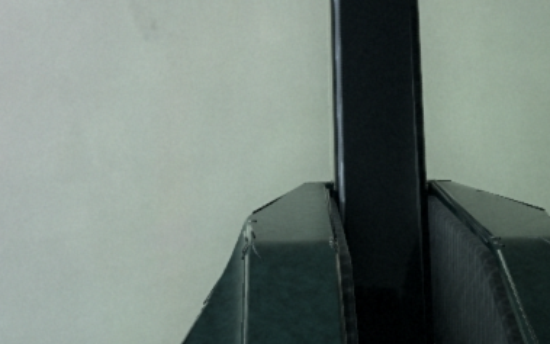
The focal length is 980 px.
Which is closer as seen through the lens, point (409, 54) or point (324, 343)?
point (324, 343)

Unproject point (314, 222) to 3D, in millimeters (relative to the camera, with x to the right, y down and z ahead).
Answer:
(3, 4, 85)

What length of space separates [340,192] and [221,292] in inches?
0.93

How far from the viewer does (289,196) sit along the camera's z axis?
0.322ft

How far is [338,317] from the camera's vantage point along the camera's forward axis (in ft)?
0.228

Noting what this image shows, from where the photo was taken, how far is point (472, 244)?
81 mm

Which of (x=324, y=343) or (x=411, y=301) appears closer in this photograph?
(x=324, y=343)

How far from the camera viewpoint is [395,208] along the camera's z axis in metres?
0.101

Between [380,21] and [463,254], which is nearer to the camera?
[463,254]

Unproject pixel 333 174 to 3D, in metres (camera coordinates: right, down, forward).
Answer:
(0.006, 0.000, 0.104)

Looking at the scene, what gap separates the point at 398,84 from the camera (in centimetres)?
10.4

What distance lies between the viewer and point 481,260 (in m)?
0.078

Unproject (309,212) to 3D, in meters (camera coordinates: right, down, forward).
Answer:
(0.003, 0.004, 0.090)

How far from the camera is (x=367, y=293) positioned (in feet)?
0.324

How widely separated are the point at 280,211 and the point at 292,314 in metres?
0.022

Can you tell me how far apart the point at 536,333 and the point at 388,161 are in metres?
0.037

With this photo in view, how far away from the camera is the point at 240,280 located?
0.082 meters

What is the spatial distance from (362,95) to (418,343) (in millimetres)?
27

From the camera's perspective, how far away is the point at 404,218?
0.330 feet
